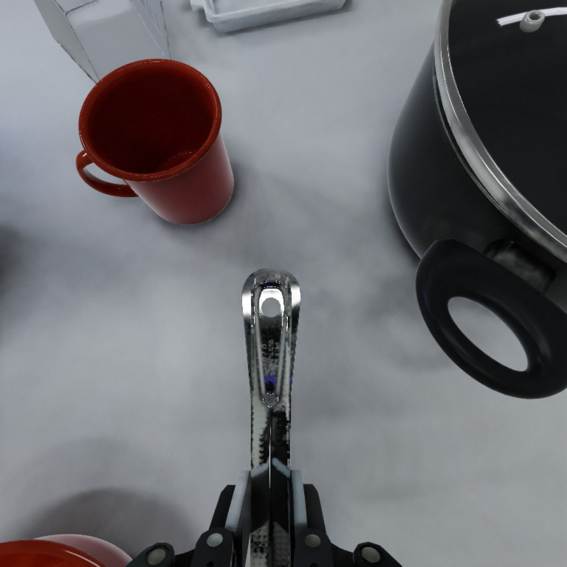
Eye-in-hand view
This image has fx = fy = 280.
Operator: How much is the distance from the red cup at pixel column 162, row 137 to the large silver spoon at pixel column 268, row 352? No need to be exact. Reply in plain English.
Robot: The 3D distance between the red cup at pixel column 162, row 137 and the large silver spoon at pixel column 268, row 352 comes to 22 cm.
Operator: Judging from the image, how far is the black pot at pixel column 453, row 217 from point column 480, row 289? No need to be exact. Reply in plain English.
Robot: A straight line from the black pot at pixel column 453, row 217 to point column 480, row 289 would be 6 cm long.
Operator: is the red cup at pixel column 162, row 137 behind the black pot at pixel column 453, row 217 depth-wise
Reply YES or NO.
Robot: YES
Operator: Estimate the camera's range to the large silver spoon at pixel column 268, row 352. No need to be exact. Reply in plain English.
Robot: Along the camera's viewing axis, the large silver spoon at pixel column 268, row 352 is 13 cm out.
